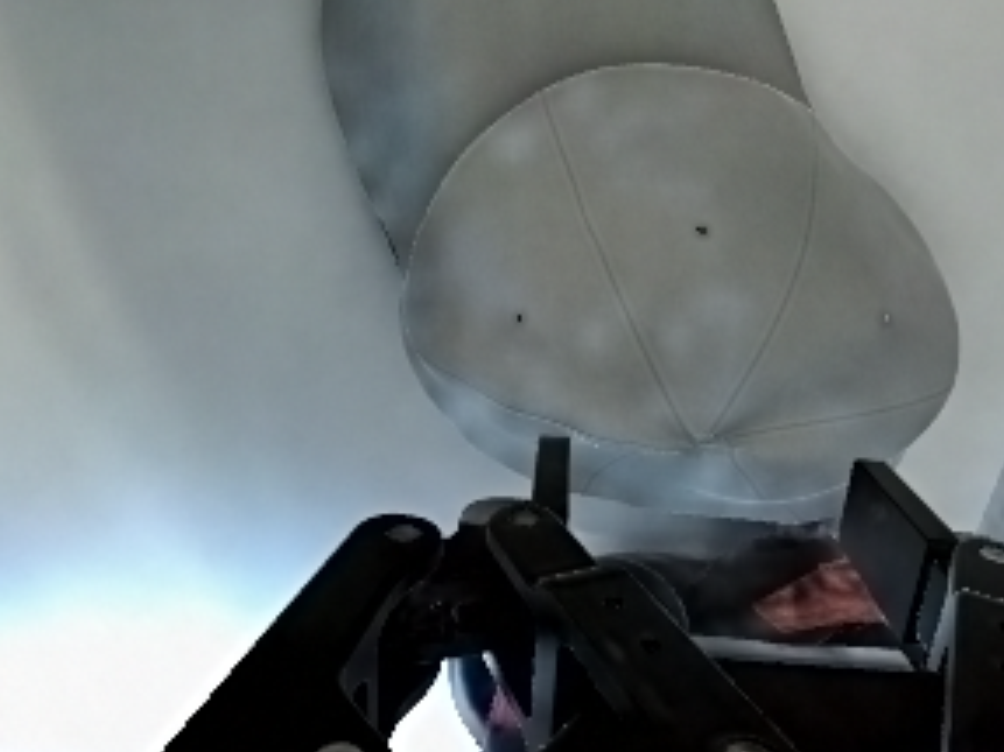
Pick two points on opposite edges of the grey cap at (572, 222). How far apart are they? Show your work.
Physical size ≈ 16.2 cm
Edge pixels: (399, 324), (804, 88)
Apparent size = √((804 − 399)² + (324 − 88)²) = 469 px
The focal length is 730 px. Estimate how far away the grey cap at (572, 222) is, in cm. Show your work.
Depth = focal length × physical size / apparent size = 730 × 16.2 / 469 = 25.2 cm
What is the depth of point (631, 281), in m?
0.203
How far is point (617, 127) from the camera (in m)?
0.214
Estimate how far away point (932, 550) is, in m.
0.126
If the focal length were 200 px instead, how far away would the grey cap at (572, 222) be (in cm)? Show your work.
Depth = focal length × physical size / apparent size = 200 × 16.2 / 469 = 6.9 cm
